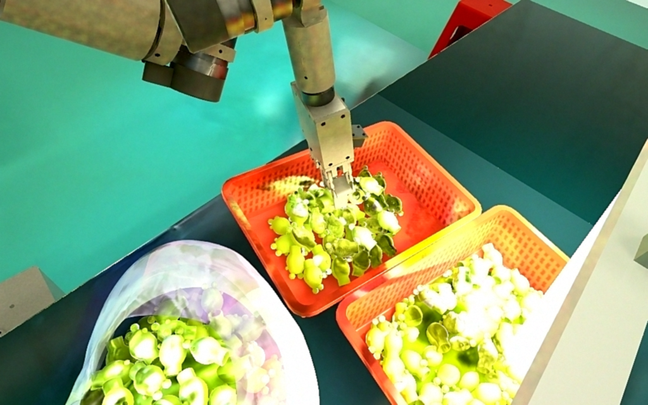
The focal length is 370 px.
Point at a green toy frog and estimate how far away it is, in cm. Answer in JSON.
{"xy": [368, 242], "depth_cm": 65.9}
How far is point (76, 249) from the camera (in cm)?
144.2
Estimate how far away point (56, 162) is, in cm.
169.1
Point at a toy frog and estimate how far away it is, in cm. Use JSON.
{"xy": [171, 343], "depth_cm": 46.6}
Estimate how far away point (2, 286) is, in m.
1.030
